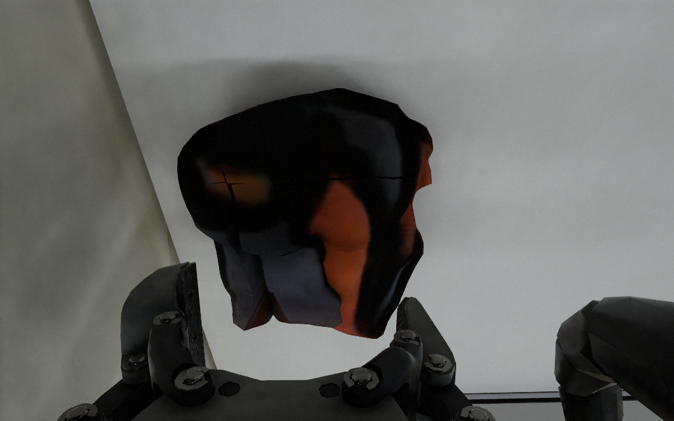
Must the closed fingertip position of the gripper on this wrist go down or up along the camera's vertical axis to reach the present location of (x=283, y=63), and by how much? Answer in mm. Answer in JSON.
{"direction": "up", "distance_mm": 125}

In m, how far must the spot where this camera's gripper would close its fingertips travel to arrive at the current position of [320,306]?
0.023

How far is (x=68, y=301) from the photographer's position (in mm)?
199

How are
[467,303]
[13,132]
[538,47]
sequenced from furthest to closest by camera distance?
[467,303] > [538,47] > [13,132]

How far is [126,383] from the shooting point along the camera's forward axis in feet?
0.410

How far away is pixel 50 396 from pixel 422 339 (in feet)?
0.565

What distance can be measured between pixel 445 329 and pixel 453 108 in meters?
0.202

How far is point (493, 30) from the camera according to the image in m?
0.214

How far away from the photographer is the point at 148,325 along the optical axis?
13.3 centimetres

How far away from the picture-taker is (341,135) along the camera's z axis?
0.189 metres

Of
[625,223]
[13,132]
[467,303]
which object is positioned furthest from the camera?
[467,303]

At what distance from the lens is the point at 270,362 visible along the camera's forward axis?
379 millimetres

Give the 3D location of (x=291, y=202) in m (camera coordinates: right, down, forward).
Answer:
(-0.021, -0.004, 0.191)

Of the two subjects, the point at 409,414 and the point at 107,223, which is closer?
the point at 409,414

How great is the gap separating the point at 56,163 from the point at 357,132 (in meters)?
0.147

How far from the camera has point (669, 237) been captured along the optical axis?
293 mm

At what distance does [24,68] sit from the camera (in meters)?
0.178

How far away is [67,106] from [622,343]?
0.246 meters

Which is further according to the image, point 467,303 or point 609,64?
point 467,303

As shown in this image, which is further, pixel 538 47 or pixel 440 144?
pixel 440 144

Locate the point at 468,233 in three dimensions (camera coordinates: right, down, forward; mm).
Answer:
(95, 16, 291)

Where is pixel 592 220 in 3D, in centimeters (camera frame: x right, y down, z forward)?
(18.1, 0.7, 28.4)

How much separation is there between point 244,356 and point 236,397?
29.4 centimetres

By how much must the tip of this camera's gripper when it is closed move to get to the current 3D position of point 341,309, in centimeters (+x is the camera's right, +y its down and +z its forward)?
(1.8, 0.9, 2.5)

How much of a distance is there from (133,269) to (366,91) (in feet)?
0.616

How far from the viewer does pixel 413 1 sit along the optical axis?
0.206 meters

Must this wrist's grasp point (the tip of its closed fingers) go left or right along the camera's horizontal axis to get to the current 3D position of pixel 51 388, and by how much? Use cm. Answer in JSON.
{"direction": "left", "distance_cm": 11.6}
